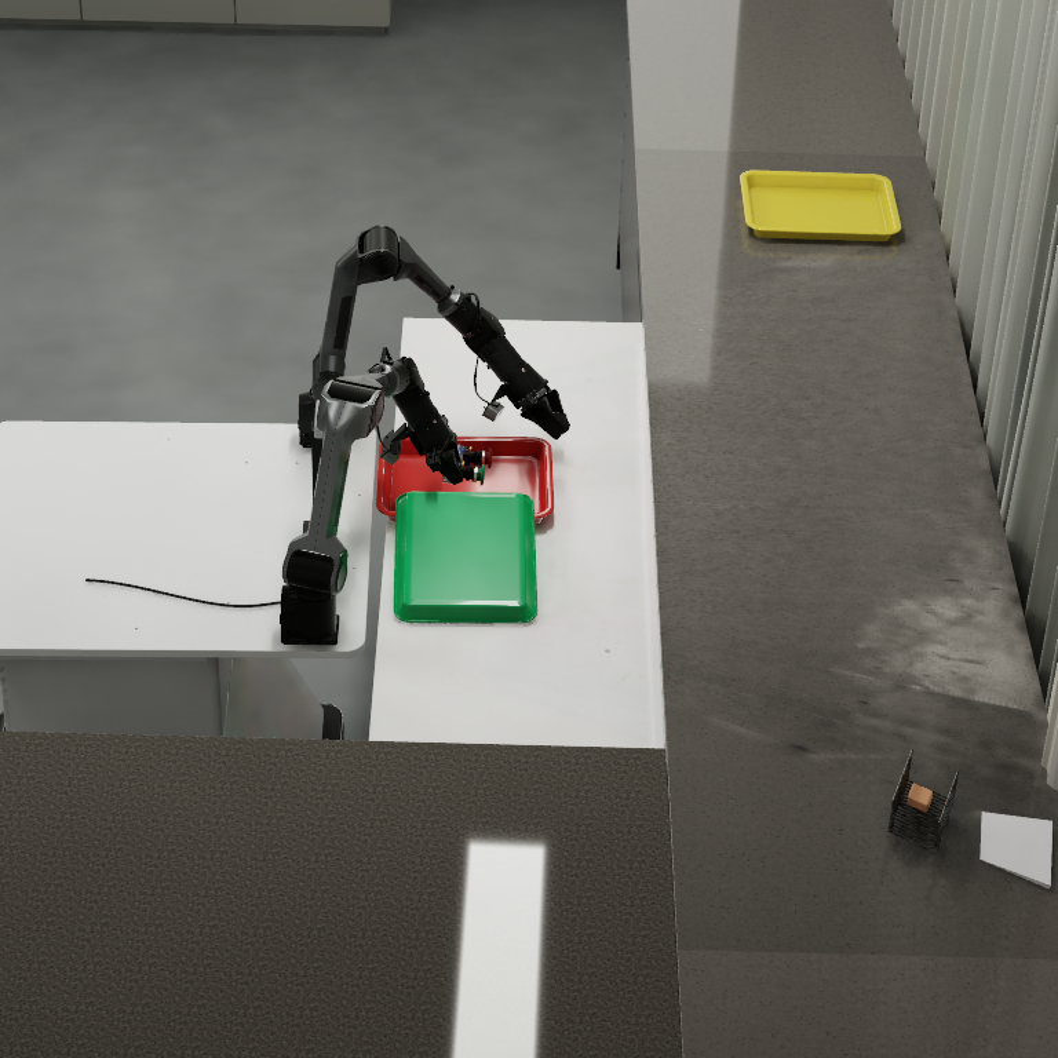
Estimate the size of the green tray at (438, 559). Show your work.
True size ≈ 24.6 cm
Opposite edges: (393, 557), (535, 557)
Apparent size = 535 - 393 = 142 px
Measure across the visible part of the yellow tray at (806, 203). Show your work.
True size ≈ 31.7 cm
Opposite edges: (742, 203), (896, 208)
Apparent size = sqrt((896 - 742)^2 + (208 - 203)^2) = 154 px
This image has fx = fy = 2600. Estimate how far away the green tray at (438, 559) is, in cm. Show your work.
Distance from the camera = focal length * true size / apparent size = 2600 * 24.6 / 142 = 450.4 cm
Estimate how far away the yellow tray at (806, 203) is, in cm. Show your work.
Distance from the camera = focal length * true size / apparent size = 2600 * 31.7 / 154 = 535.2 cm
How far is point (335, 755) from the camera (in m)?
3.975
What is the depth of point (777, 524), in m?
4.496
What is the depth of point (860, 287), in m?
5.155
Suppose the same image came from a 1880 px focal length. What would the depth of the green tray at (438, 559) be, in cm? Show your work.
Distance from the camera = focal length * true size / apparent size = 1880 * 24.6 / 142 = 325.7 cm
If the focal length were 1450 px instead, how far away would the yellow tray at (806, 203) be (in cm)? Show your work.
Distance from the camera = focal length * true size / apparent size = 1450 * 31.7 / 154 = 298.5 cm
